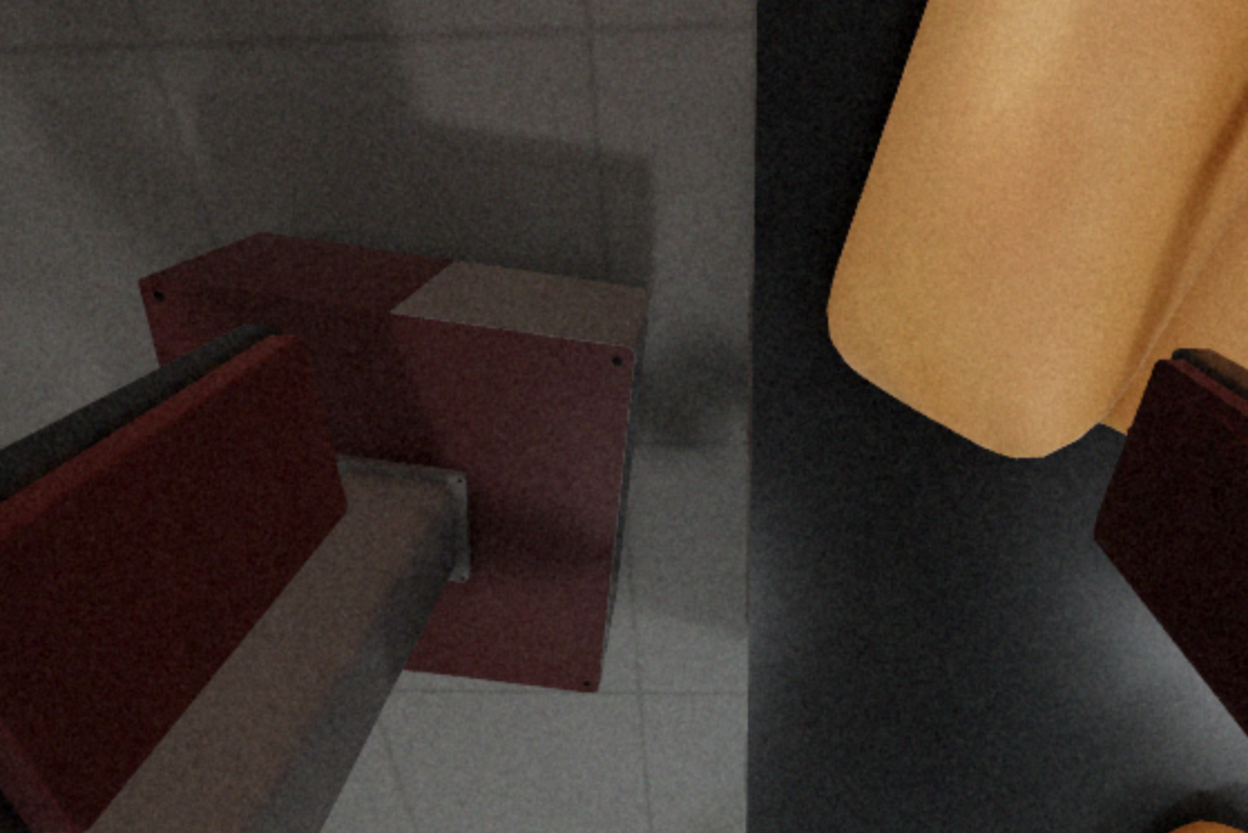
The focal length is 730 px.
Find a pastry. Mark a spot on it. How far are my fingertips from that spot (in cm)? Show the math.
Where the fingertips would meet: pixel (713, 439), depth: about 7.9 cm
Pastry: pixel (1019, 273), depth: about 13.7 cm
Forward = object depth - fingertip depth = 13.7 - 7.9 = 5.8 cm
Right of the fingertips: about 6.0 cm
Down from the fingertips: about -3.6 cm
Distance = sqrt(forward^2 + right^2 + down^2) = sqrt(5.8^2 + 6.0^2 + (-3.6)^2) = 9.1 cm
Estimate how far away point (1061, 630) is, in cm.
24.0
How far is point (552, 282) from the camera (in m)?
1.035
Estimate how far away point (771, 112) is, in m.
0.165
